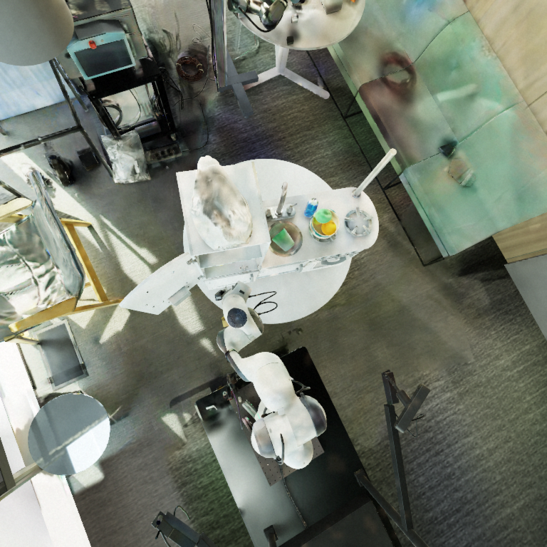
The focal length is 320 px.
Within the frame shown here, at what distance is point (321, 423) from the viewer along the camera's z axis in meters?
0.90

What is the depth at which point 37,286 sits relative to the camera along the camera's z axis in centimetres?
200.3

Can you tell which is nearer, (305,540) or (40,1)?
(40,1)

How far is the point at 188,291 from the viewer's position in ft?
4.28

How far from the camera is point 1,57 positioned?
1.617 ft

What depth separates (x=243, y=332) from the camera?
45.65 inches

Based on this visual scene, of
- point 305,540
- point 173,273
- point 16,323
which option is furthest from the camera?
point 16,323

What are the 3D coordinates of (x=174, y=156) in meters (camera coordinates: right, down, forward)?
(-0.815, -0.968, 2.676)

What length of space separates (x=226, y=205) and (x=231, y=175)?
162mm

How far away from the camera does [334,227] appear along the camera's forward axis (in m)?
1.39

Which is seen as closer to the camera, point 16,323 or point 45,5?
point 45,5

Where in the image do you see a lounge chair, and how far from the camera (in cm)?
(52, 262), 210.0 cm

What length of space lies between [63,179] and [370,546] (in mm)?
3012

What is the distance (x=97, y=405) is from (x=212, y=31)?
8.448 feet

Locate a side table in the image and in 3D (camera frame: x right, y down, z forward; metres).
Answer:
(56, 446), at (-1.280, 1.020, 1.911)

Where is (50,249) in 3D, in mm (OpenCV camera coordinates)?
(-1344, -144, 1950)

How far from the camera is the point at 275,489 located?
151.8cm

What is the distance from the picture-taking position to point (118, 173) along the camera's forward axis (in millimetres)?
2553

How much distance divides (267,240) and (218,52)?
2.10 meters
